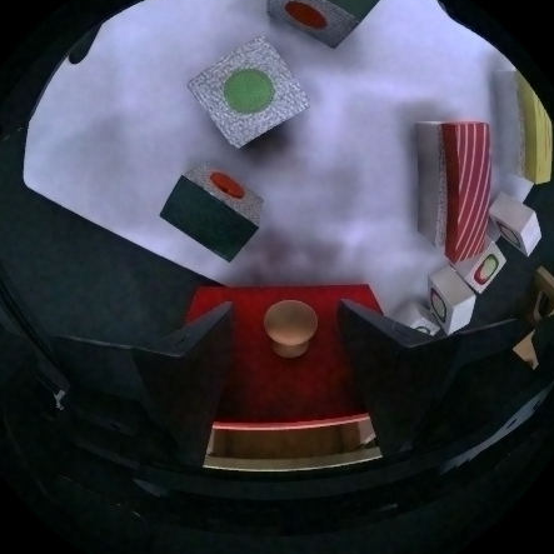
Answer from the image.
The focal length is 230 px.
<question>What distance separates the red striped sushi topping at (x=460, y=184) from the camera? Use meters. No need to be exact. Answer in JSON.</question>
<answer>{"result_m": 0.08}</answer>
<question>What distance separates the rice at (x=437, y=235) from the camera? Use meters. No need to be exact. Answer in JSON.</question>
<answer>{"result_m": 0.11}</answer>
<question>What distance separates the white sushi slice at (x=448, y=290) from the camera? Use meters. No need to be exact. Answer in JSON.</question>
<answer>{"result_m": 0.13}</answer>
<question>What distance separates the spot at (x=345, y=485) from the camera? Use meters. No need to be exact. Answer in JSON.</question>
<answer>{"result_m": 0.02}</answer>
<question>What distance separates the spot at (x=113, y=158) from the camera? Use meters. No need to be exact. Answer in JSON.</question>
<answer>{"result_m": 0.10}</answer>
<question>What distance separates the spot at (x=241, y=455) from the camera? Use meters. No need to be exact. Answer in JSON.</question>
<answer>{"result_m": 0.16}</answer>
